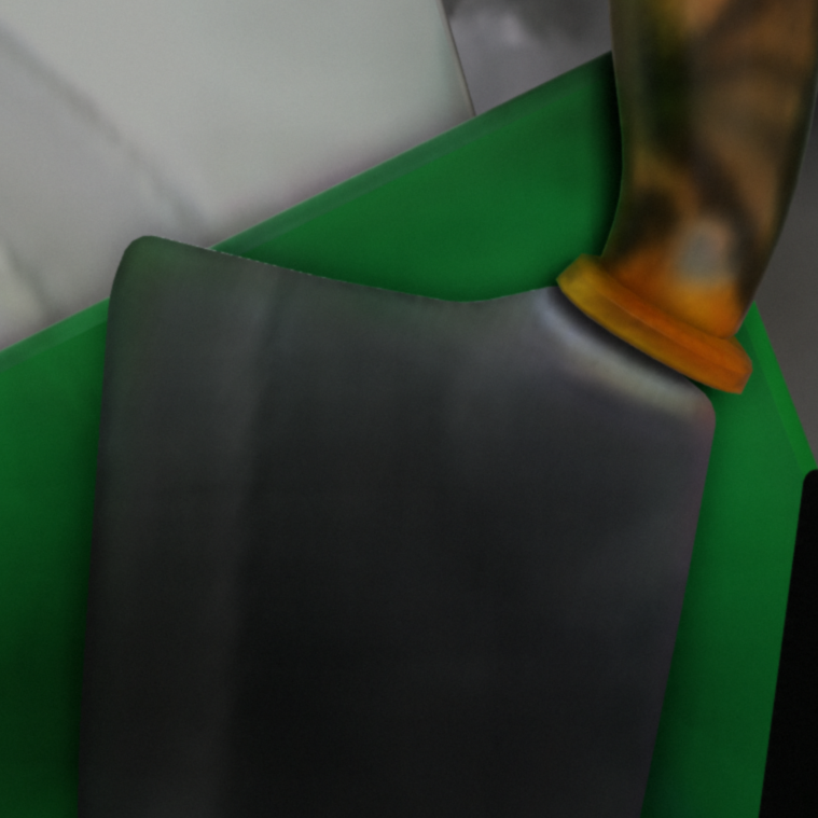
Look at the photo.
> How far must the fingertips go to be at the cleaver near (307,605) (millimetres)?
Around 108 millimetres to the cleaver near (307,605).
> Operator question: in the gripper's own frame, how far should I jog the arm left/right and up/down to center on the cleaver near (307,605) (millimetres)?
Move the gripper 7 millimetres to the left and 43 millimetres down.
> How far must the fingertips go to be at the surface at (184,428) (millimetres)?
Around 106 millimetres to the surface at (184,428).
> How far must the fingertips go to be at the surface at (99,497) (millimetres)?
Around 111 millimetres to the surface at (99,497).
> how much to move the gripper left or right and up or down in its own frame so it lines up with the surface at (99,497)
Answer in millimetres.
The in-plane displacement from the gripper axis to the surface at (99,497) amounts to 37 millimetres to the left and 27 millimetres down.
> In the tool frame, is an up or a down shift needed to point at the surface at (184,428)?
For pointing at the surface at (184,428), the required vertical shift in the gripper frame is down.
